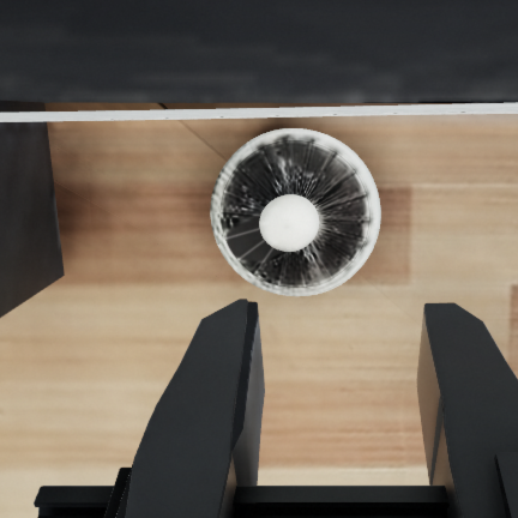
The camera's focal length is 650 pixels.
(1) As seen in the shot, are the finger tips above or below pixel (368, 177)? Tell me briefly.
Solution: In the shot, the finger tips are below pixel (368, 177).
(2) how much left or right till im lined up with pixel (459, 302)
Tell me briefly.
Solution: From here, 1.4 inches to the right.
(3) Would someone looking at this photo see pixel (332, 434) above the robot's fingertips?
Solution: No.
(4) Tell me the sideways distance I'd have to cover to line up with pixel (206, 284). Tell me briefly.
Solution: 1.6 inches to the left, more or less.
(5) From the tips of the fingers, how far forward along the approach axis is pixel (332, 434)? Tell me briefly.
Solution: Around 1.3 inches to go.
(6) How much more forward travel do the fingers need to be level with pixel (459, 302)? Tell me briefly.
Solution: Looks like 2.0 inches.
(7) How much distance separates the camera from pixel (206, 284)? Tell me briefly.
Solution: I'd say 7.7 inches.
